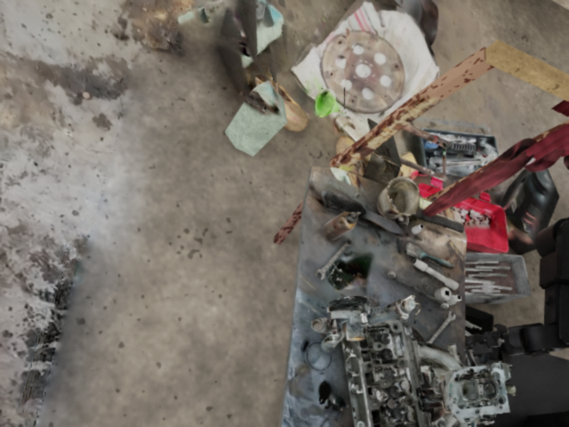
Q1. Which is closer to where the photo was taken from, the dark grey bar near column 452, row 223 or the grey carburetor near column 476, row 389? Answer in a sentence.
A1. Looking at the dark grey bar near column 452, row 223 and the grey carburetor near column 476, row 389, what sits nearer the lens is the grey carburetor.

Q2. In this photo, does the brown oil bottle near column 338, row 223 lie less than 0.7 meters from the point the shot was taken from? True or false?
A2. false

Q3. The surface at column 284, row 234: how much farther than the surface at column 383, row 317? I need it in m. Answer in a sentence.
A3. Along the optical axis, the surface at column 284, row 234 lies beyond the surface at column 383, row 317 by 0.73 meters.

